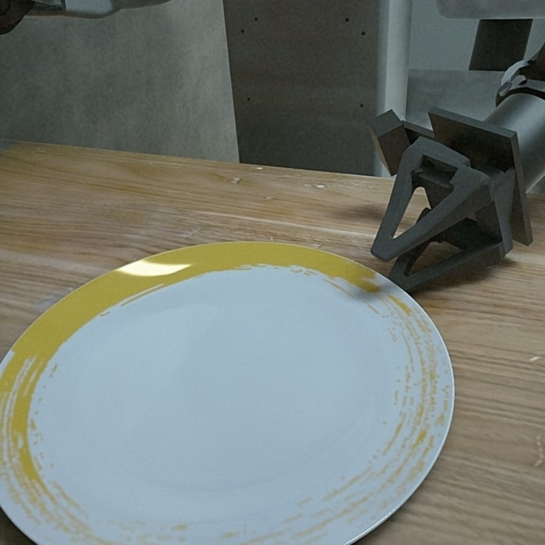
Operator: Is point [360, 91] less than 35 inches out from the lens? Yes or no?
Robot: yes
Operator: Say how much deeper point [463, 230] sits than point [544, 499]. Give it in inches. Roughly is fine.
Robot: 6 inches
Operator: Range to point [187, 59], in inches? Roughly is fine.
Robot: 58 inches
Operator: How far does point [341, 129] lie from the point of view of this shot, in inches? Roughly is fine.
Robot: 27 inches
